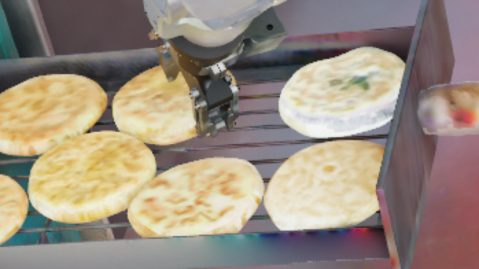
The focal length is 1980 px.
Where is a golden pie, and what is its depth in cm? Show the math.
Location: (78, 177)
Opposite edges: (29, 192), (154, 161)
Size in the image = sqrt((154 - 29)**2 + (192 - 161)**2) = 129 px
Actual size ~ 11.7 cm
Depth = focal length * actual size / size in the image = 1980 * 11.7 / 129 = 179.6 cm
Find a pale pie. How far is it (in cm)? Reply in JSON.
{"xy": [368, 80], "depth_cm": 180.2}
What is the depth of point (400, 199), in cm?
163.5
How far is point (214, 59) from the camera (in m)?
1.65
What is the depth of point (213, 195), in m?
1.72
